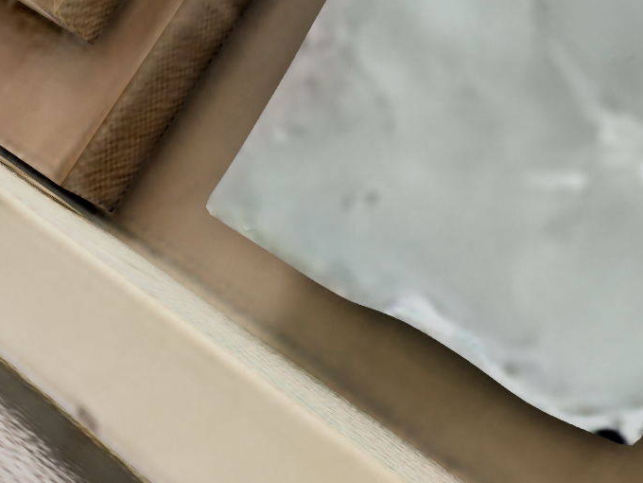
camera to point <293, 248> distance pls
0.14 meters
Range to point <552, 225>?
0.13 meters
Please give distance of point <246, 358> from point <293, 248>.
0.02 meters
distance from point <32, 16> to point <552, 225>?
0.10 meters
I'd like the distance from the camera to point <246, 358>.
0.12 meters
